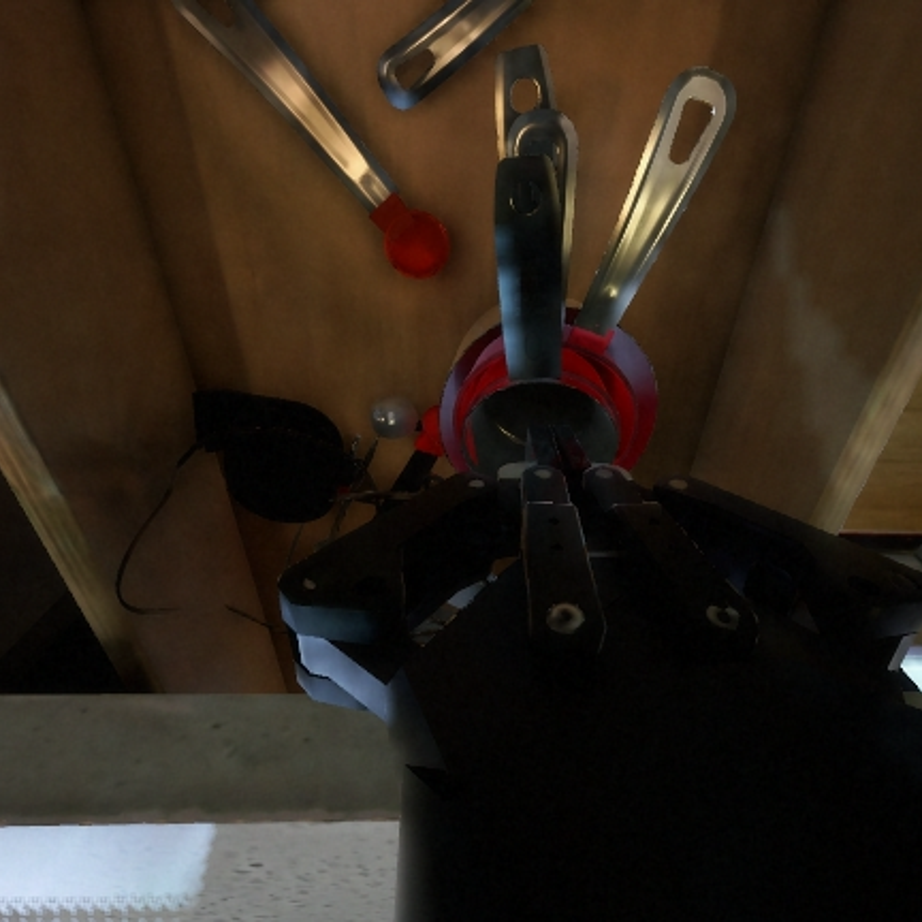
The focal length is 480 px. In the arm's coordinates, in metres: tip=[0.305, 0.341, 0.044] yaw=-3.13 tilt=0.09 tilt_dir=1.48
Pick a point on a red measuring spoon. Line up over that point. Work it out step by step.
Red measuring spoon: at (312, 107)
Spot straight below the gripper: (534, 399)
Gap right in the image ≈ -0.083 m
Gap up in the image ≈ 0.101 m
Image right, in the arm's axes = (cos(yaw), sin(yaw)) = (cos(-3.13), sin(-3.13)) = (-1.000, -0.012)
Image up, in the arm's axes = (-sin(yaw), cos(yaw)) = (0.012, -1.000)
Move = gap right × image right + gap up × image up = -0.083 × (-1.000, -0.012) + 0.101 × (0.012, -1.000) = (0.084, -0.100) m
New position = tip + move = (0.305, 0.341) + (0.084, -0.100) = (0.389, 0.241) m
Length of the move = √(0.084² + (-0.100)²) = 0.131 m
Lined up to begin with (within 0.02 m)? 0.131 ≥ 0.02, so no
